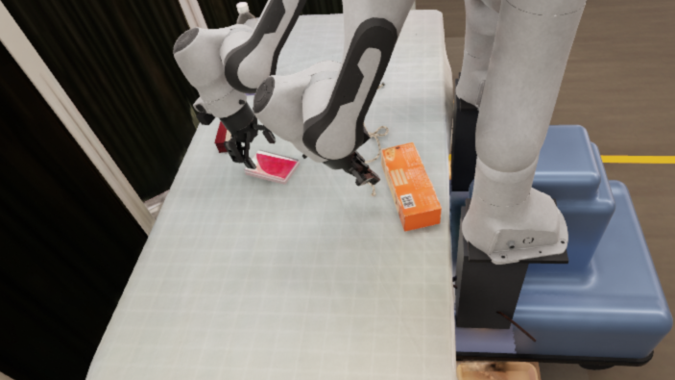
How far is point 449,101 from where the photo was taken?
1.41m

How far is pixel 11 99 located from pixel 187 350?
26.59 inches

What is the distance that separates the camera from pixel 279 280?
1.03 metres

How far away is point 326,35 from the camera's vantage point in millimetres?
1677

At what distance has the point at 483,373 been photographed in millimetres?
1337

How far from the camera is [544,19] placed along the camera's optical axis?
0.61 metres

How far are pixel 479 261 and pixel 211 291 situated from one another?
1.888 ft

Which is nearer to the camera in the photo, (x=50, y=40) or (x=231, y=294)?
(x=231, y=294)

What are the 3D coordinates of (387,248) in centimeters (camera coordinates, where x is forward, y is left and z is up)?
(103.9, -11.2, -13.0)

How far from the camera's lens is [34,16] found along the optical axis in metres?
1.60

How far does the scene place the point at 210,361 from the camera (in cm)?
92.4

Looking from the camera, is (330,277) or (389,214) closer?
(330,277)

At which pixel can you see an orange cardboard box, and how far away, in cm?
(399, 166), 112.9 cm

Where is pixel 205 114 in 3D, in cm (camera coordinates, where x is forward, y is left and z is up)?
(114.3, 30.2, 17.4)

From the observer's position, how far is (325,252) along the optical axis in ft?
3.47

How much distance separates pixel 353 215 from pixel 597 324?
2.404ft

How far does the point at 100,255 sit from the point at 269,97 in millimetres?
907
